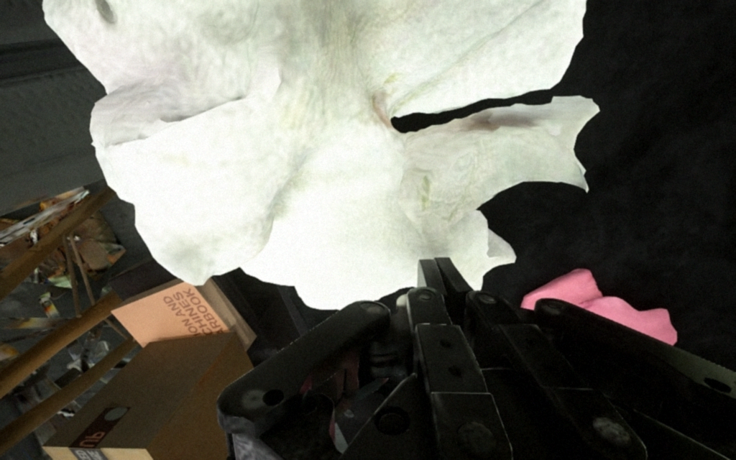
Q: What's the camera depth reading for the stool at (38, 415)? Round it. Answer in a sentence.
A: The stool at (38, 415) sits 0.93 metres from the camera.
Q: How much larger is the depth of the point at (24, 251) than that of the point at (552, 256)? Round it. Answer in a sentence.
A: Relative to the camera, the point at (24, 251) is deeper than the point at (552, 256) by 1.30 metres.
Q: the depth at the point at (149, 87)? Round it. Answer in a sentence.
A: The range from the camera to the point at (149, 87) is 0.16 metres.
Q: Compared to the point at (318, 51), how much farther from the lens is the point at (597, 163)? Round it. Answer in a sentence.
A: Taking the point at (318, 51) as the reference, the point at (597, 163) is farther away by 0.06 metres.
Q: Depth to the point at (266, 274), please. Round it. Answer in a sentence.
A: In camera coordinates, the point at (266, 274) has a depth of 0.24 metres.
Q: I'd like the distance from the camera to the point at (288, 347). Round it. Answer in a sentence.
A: The z-distance from the camera to the point at (288, 347) is 0.10 metres.
